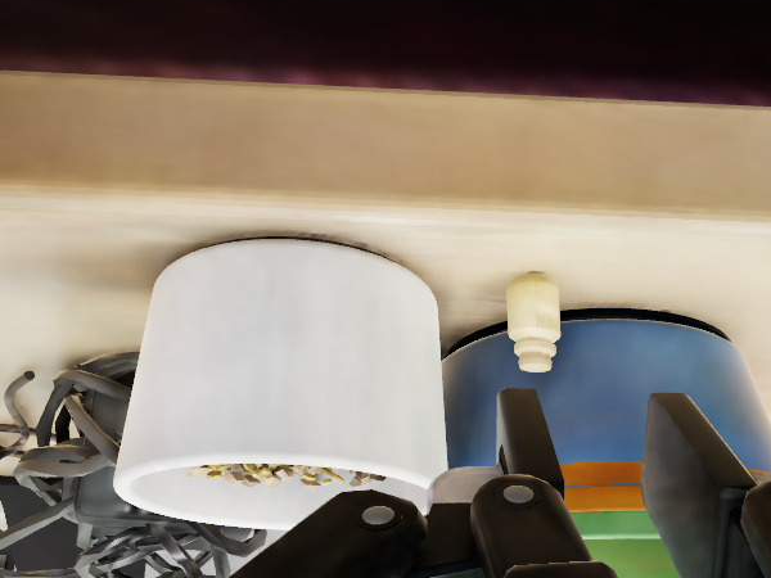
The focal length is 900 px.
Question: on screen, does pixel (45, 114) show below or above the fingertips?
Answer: Pixel (45, 114) appears above the fingertips in the photo.

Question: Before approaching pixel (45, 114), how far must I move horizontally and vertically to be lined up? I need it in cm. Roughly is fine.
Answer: Go 12 cm to the left and 5 cm up.

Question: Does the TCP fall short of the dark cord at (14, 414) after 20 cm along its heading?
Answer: No

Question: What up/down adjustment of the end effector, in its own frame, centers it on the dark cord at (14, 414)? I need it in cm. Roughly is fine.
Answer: In the gripper's own frame, the vertical correction needed to align with the dark cord at (14, 414) is 7 cm down.

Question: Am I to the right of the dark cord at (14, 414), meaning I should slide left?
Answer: Yes

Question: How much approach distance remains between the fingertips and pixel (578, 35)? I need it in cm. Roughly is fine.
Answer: 12 cm along the approach axis.

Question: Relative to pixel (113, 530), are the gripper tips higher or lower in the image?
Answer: The gripper tips are higher in the image.

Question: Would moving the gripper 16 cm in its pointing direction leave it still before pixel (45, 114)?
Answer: No

